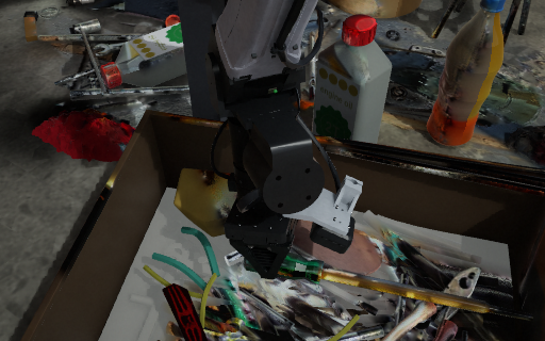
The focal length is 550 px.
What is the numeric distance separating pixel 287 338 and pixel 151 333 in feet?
0.512

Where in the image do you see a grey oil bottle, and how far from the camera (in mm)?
[365, 68], 690 mm

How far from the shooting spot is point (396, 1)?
3.527 ft

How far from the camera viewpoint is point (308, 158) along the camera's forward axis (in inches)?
18.06

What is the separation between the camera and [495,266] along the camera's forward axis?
0.694 meters

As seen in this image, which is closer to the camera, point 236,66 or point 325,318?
point 236,66

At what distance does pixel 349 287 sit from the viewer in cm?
66.9

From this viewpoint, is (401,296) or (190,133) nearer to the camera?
(401,296)

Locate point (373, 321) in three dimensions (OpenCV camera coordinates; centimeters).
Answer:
(11.9, 17.8, 65.5)

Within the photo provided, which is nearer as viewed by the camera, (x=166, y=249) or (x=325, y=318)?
(x=325, y=318)

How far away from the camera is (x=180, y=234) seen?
72.9cm

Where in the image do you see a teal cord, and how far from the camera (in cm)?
[185, 229], 66.1 cm

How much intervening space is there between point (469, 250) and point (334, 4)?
617mm

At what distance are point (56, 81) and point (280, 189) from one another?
636 millimetres

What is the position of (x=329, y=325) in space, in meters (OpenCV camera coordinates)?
(0.065, 0.177, 0.631)

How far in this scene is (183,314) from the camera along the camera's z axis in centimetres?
58.2

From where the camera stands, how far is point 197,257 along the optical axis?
706mm

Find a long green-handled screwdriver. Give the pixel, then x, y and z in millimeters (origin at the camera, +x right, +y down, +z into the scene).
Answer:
(288, 268), at (19, 110, 625)

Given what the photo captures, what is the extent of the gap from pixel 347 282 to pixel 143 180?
0.284 metres

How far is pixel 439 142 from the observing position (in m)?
0.855
